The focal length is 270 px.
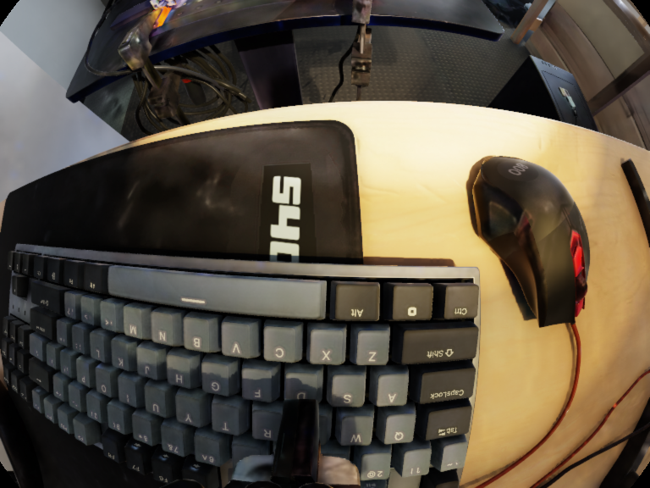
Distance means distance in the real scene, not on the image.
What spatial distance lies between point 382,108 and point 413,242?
8.9 cm

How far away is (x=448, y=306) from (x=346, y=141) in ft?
0.344

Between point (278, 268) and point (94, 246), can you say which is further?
point (94, 246)

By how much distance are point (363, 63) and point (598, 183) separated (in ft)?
0.897

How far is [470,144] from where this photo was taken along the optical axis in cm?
15.3

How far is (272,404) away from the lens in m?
0.103

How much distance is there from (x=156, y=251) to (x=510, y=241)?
20.4cm

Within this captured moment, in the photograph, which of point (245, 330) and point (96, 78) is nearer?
point (245, 330)

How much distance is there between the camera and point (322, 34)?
3.552 ft

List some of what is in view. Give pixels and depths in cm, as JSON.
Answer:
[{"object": "mouse cable", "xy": [540, 444], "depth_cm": 11.4}, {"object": "black mouse", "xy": [551, 282], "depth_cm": 10.8}]

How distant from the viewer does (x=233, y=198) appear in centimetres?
14.4

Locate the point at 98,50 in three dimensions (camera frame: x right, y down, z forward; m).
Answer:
(-0.333, -0.285, 0.221)

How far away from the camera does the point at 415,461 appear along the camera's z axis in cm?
8.9

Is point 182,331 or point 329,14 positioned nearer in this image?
point 182,331

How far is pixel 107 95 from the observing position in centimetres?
107.5

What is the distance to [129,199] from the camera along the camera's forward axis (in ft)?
0.480

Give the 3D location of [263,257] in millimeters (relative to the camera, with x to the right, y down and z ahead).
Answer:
(-32, 7, 139)

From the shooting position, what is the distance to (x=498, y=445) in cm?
12.0
